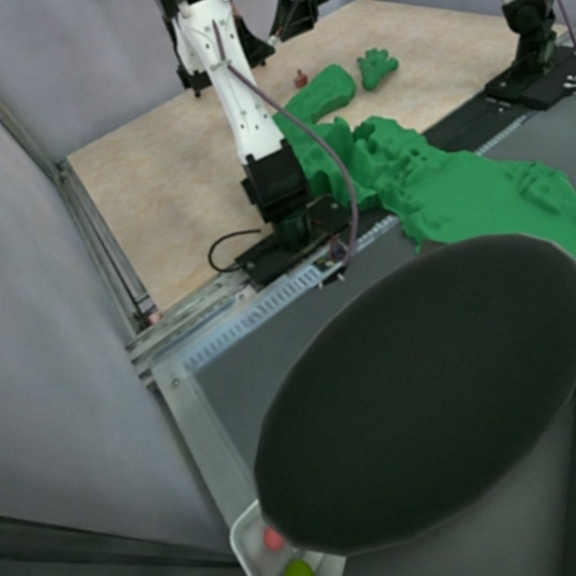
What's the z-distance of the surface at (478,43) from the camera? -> about 88.3 centimetres
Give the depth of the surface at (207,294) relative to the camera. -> about 60.3 centimetres
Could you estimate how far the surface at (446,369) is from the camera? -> about 7.4 centimetres
